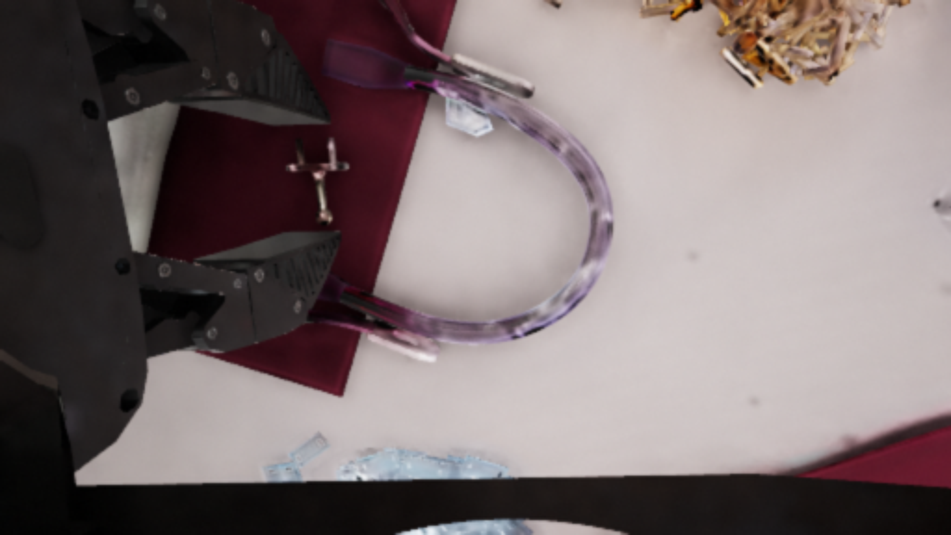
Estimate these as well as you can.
Pixel (766, 422) lies to the gripper's right.
The left/right displacement of pixel (615, 49) relative to the tool tip is 13.8 cm right.
From the hand camera's perspective, the small pale rectangular strip @ (311, 454) is offset from the gripper centerline by 15.1 cm down.
In the pointing direction, the distance still to close between the jaws and the small pale rectangular strip @ (311, 454) is 0.7 cm.
To be level with pixel (615, 49), the gripper must still advance 0.9 cm.
